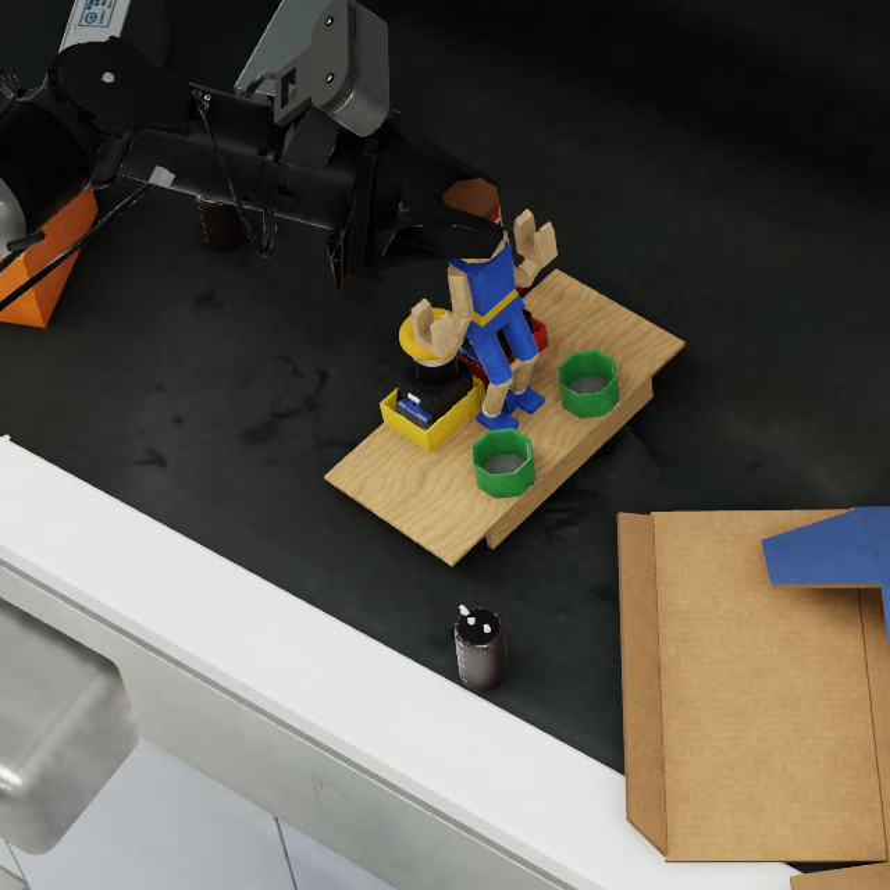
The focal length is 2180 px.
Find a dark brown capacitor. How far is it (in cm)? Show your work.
Position in the image: (476, 627)
Edges: (456, 650), (505, 646)
Apparent size = √((505 - 456)² + (650 - 646)²) = 49 px
Actual size ≈ 2.8 cm
Distance from the camera = focal length · actual size / apparent size = 2180 · 2.8 / 49 = 124.6 cm
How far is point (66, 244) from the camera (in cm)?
147.0
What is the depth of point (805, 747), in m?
1.22
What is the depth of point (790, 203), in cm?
147.9
